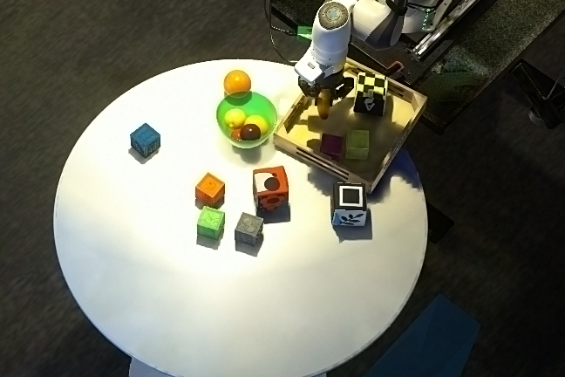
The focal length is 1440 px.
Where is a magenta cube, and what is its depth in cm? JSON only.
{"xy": [331, 144], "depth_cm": 357.0}
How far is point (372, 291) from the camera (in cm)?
341.7
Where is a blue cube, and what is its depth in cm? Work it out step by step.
Pixel: (145, 138)
Edge pixels: (136, 150), (155, 130)
Size in pixels = sqrt((155 - 136)^2 + (150 - 130)^2) = 28 px
Physical size ≈ 7.2 cm
Distance = focal length * physical size / size in pixels = 1440 * 7.2 / 28 = 370.3 cm
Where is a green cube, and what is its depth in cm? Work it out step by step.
Pixel: (206, 222)
Edge pixels: (206, 237), (215, 209)
Size in pixels = sqrt((215 - 206)^2 + (237 - 209)^2) = 29 px
Physical size ≈ 7.2 cm
Distance = focal length * physical size / size in pixels = 1440 * 7.2 / 29 = 357.5 cm
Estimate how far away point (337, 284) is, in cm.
342.6
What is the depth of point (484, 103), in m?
4.994
